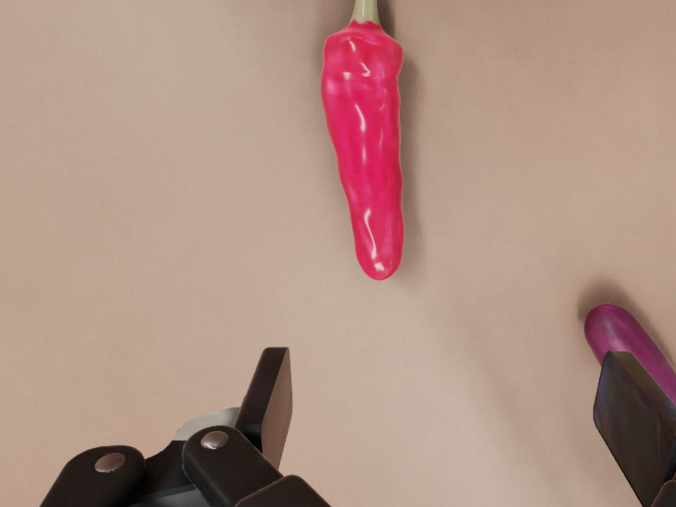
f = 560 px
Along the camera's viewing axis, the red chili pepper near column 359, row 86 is twenty-eight centimetres out.
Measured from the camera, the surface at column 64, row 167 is thirty-five centimetres away.
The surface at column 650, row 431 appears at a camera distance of twelve centimetres.
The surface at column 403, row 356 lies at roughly thirty-seven centimetres from the camera.
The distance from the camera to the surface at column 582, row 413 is thirty-eight centimetres.
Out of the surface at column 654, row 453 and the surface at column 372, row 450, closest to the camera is the surface at column 654, row 453.
